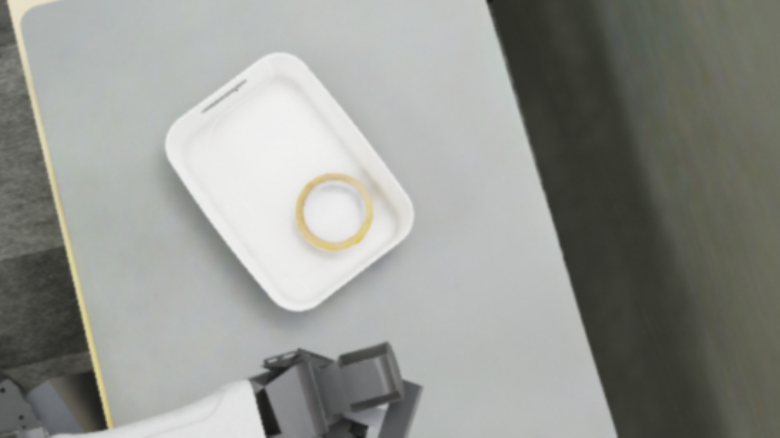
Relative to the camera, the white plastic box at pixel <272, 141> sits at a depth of 140 centimeters.
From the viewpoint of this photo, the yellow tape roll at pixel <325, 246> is 135 centimeters away.
